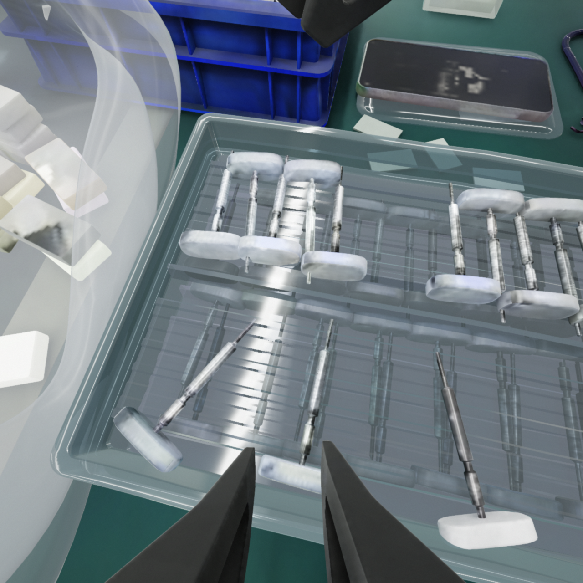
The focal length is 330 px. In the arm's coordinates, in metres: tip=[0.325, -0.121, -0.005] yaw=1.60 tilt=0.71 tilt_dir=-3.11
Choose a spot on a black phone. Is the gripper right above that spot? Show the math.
Black phone: at (520, 100)
Spot straight below the gripper: (290, 453)
Gap right in the image ≈ 0.194 m
Gap up in the image ≈ 0.277 m
Image right, in the arm's axes = (cos(yaw), sin(yaw)) = (cos(1.60), sin(1.60)) = (-0.029, 1.000)
Image up, in the arm's axes = (-sin(yaw), cos(yaw)) = (-1.000, -0.029)
Move = gap right × image right + gap up × image up = 0.194 × (-0.029, 1.000) + 0.277 × (-1.000, -0.029) = (-0.283, 0.186) m
New position = tip + move = (0.325, -0.121) + (-0.283, 0.186) = (0.042, 0.065) m
Length of the move = √((-0.283)² + 0.186²) = 0.339 m
Lined up (within 0.02 m)? 0.339 ≥ 0.02, so no
